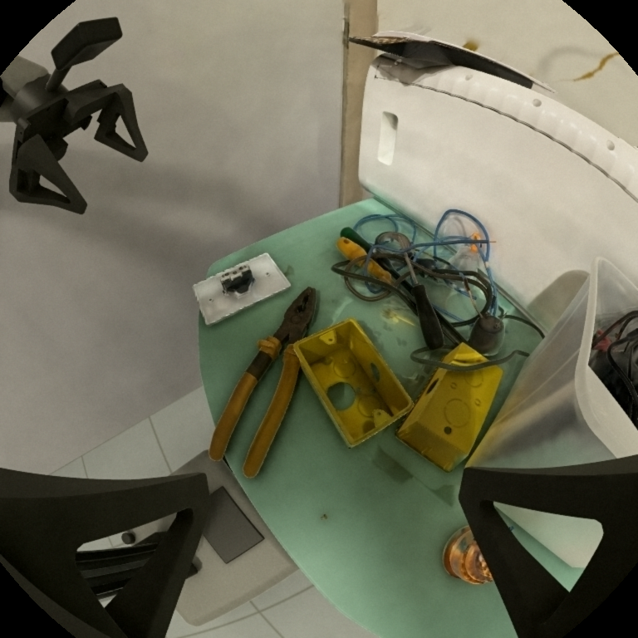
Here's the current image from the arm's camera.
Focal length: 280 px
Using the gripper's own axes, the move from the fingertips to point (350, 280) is 3.6 cm to the right, 12.0 cm up and 27.8 cm forward.
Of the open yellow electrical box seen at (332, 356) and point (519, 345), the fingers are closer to the open yellow electrical box seen at (332, 356).
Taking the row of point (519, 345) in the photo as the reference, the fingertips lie below it.
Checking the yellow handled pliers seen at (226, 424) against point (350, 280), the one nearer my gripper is the yellow handled pliers.
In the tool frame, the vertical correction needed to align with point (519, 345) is 3.1 cm up.
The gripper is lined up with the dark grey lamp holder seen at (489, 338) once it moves 18.5 cm to the right and 4.4 cm up.
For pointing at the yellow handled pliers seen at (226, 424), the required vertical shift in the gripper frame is down.
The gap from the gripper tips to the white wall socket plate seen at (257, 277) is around 31.8 cm.
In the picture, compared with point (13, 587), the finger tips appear higher.
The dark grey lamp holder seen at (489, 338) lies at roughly 26.8 cm from the camera.
